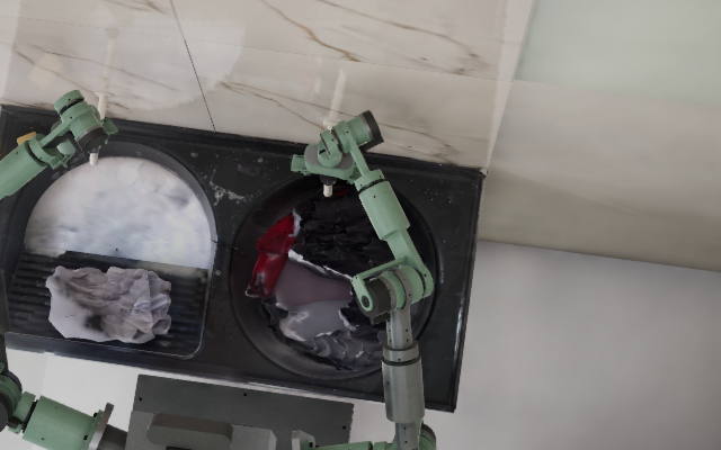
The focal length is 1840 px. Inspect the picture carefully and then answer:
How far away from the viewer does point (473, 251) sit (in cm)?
405.2

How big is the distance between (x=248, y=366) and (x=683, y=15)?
1.498 m

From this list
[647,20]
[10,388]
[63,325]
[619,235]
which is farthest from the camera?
[619,235]

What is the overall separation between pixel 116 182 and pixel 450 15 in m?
1.376

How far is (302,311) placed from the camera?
413.7 cm

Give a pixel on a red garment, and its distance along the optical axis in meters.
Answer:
[269,264], 4.128 meters

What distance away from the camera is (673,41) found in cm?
303.4

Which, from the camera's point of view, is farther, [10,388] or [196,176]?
[196,176]

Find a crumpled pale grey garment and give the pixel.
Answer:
(123, 291)

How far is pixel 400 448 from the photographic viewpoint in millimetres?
3473

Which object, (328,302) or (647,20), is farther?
(328,302)

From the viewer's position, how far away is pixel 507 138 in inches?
150.28

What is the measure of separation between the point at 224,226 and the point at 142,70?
54.4cm

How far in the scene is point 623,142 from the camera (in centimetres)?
371.5

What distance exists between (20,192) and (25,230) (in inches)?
4.33

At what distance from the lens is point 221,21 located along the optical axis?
10.701ft

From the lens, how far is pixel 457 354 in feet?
13.156

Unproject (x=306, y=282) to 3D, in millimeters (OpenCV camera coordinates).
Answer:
(-121, 131, 4154)

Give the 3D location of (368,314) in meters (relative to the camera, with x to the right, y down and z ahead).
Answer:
(0.015, 0.163, 3.347)
